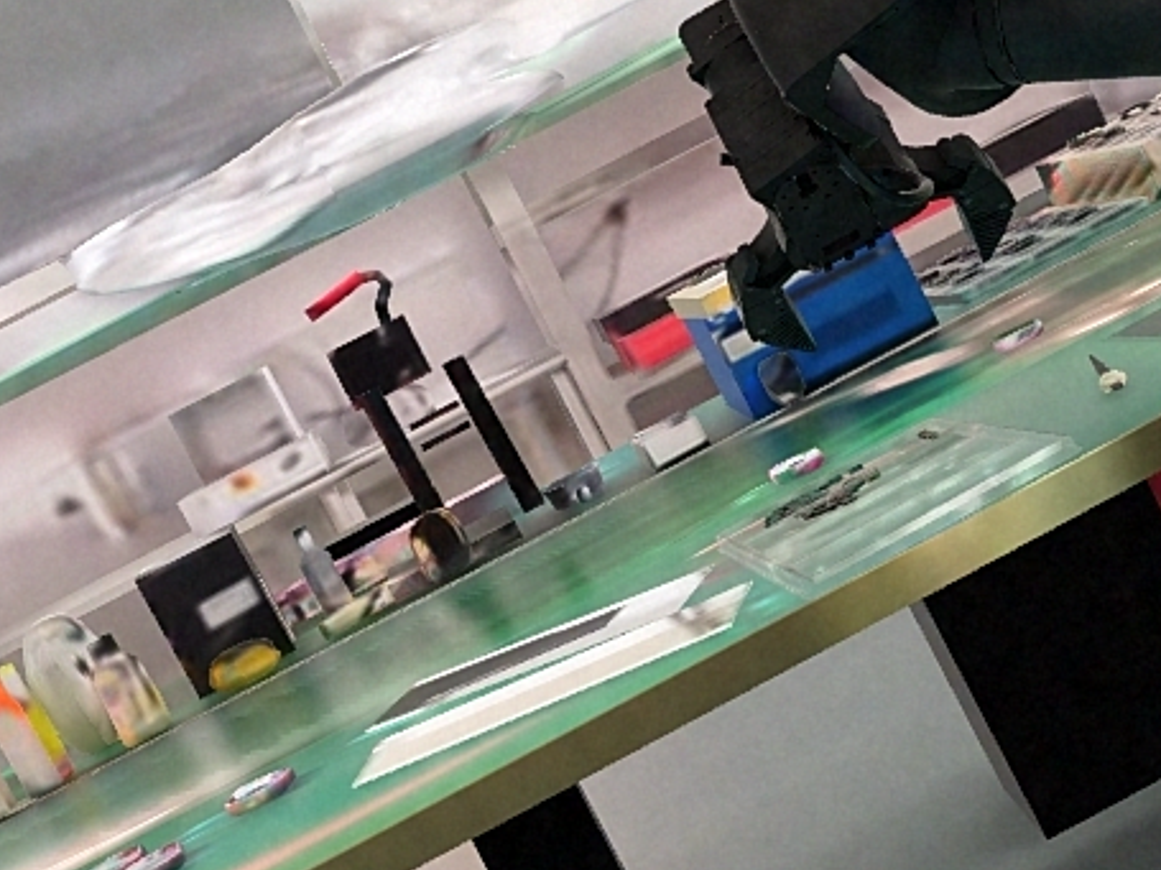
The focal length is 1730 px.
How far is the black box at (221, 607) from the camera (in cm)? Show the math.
Actual span: about 11.9 cm
Endpoints: (166, 638), (264, 583)
Span in the image = sqrt((264 - 166)^2 + (638 - 583)^2) = 112 px
Distance from the camera = focal length * actual span / span in the image = 1730 * 11.9 / 112 = 183.8 cm
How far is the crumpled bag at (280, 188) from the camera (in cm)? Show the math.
Actual span: about 35.0 cm
Endpoints: (79, 289), (499, 79)
Span in the image = sqrt((499 - 79)^2 + (289 - 79)^2) = 470 px
Distance from the camera = focal length * actual span / span in the image = 1730 * 35.0 / 470 = 128.8 cm
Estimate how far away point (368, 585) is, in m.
2.066
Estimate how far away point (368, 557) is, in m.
2.065
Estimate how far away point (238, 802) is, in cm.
124.4
